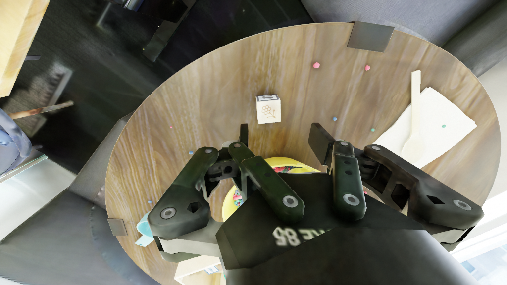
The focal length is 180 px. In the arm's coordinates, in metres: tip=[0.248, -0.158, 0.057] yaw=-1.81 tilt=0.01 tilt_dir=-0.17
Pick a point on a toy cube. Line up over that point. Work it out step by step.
Toy cube: pixel (266, 107)
Spot straight below the gripper: (269, 109)
Error right in the image ≈ -0.004 m
Error up in the image ≈ 0.002 m
Image right, in the arm's axes = (cos(yaw), sin(yaw)) = (cos(-1.81), sin(-1.81)) = (-0.237, -0.972)
Image up, in the arm's axes = (-sin(yaw), cos(yaw)) = (0.972, -0.237)
Move = error right × image right + error up × image up = -0.004 × (-0.237, -0.972) + 0.002 × (0.972, -0.237) = (0.003, 0.003) m
Goal = tip + move = (0.248, -0.158) + (0.003, 0.003) = (0.251, -0.155) m
Length of the move = √(0.003² + 0.003²) = 0.004 m
Already lined up (within 0.02 m)? 0.004 < 0.02, so yes
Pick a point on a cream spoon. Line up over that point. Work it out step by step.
Cream spoon: pixel (418, 150)
Spot straight below the gripper: (269, 109)
Error right in the image ≈ 0.250 m
Error up in the image ≈ -0.077 m
Image right, in the arm's axes = (cos(yaw), sin(yaw)) = (cos(-1.81), sin(-1.81)) = (-0.237, -0.972)
Image up, in the arm's axes = (-sin(yaw), cos(yaw)) = (0.972, -0.237)
Move = error right × image right + error up × image up = 0.250 × (-0.237, -0.972) + (-0.077) × (0.972, -0.237) = (-0.134, -0.225) m
Goal = tip + move = (0.248, -0.158) + (-0.134, -0.225) = (0.114, -0.383) m
Length of the move = √((-0.134)² + (-0.225)²) = 0.262 m
Already lined up (within 0.02 m)? 0.262 ≥ 0.02, so no
